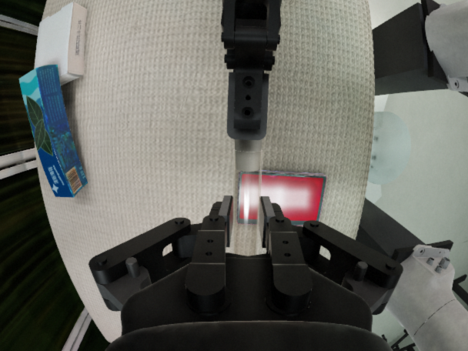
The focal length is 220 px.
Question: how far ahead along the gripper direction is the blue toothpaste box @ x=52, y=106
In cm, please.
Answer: 9.1 cm.

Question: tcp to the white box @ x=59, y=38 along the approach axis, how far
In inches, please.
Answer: 4.2 in.

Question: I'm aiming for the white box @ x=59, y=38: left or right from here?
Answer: Left.

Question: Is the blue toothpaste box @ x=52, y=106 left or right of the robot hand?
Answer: Left.

